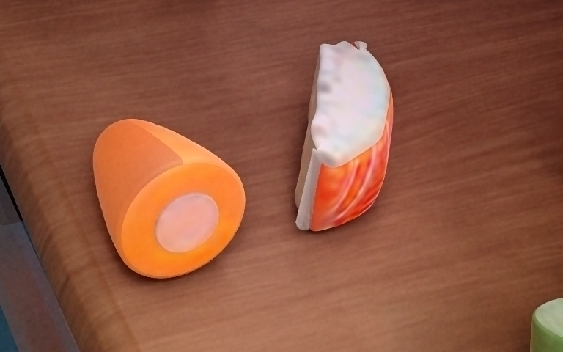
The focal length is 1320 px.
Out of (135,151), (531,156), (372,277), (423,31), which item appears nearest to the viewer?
(135,151)

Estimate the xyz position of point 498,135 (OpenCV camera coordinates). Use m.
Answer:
(0.067, -0.013, 0.406)

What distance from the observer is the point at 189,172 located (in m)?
0.33

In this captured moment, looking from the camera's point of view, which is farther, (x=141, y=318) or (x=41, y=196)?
(x=41, y=196)

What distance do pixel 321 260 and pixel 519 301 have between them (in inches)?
2.17

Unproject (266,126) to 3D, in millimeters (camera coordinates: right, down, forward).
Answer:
(-4, -15, 393)

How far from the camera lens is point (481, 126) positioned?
1.338ft

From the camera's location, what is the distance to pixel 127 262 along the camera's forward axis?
1.092 ft

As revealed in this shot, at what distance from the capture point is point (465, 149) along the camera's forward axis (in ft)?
1.31

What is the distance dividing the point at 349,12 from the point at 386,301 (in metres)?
0.12

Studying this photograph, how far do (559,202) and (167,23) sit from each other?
13.5 centimetres

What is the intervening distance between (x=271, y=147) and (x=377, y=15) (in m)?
0.08

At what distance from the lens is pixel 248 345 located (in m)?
0.33

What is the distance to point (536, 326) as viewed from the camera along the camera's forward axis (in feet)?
1.01

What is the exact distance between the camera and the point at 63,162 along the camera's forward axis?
0.37m

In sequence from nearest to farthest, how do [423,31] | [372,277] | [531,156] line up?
1. [372,277]
2. [531,156]
3. [423,31]

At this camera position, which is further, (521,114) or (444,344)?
(521,114)

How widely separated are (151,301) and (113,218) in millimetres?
26

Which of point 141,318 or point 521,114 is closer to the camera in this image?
point 141,318

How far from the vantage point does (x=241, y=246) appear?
0.36 meters

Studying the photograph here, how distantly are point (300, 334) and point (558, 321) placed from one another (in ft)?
0.22

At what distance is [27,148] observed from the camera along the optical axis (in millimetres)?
374

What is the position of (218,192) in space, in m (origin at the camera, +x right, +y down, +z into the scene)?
(-0.016, 0.004, 0.335)
